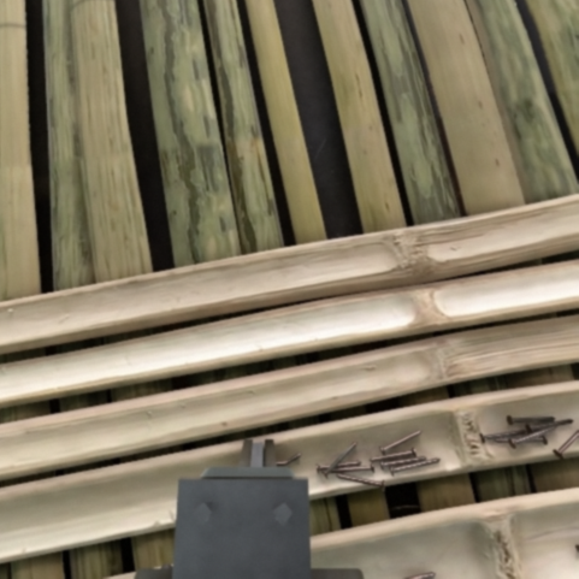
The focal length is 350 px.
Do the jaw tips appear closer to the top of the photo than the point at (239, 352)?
No.
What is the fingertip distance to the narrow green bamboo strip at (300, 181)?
14.7 centimetres.
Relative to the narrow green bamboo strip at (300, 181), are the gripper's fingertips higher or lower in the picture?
Lower.
